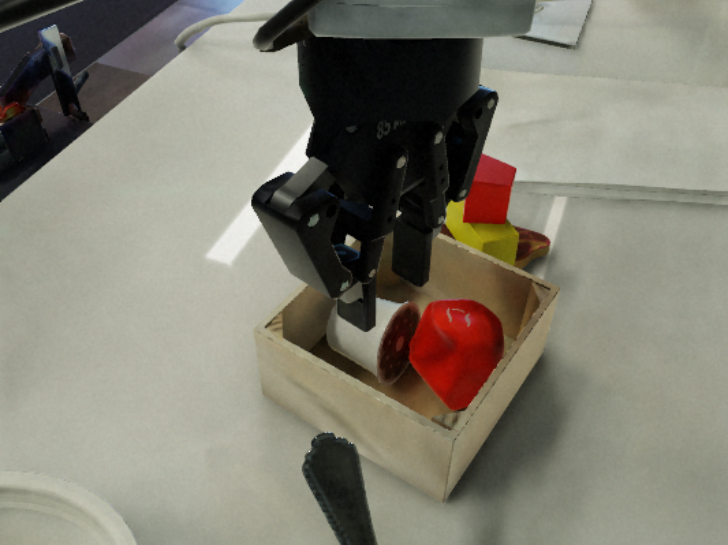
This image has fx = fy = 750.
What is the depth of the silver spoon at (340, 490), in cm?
32.4
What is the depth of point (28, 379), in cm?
45.3
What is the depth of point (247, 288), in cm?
52.0
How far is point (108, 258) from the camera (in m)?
0.53
